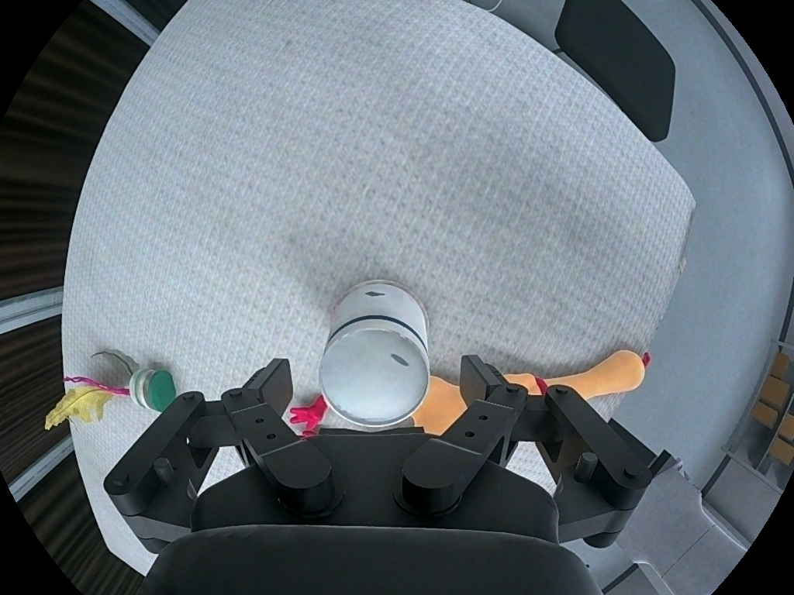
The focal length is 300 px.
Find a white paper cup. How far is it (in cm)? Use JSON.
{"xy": [384, 331], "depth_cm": 13.2}
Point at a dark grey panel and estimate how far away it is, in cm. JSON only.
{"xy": [626, 51], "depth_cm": 39.3}
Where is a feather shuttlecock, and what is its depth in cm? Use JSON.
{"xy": [147, 390], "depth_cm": 18.8}
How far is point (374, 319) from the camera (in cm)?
13.8
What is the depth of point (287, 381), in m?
0.133
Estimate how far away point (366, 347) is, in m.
0.133
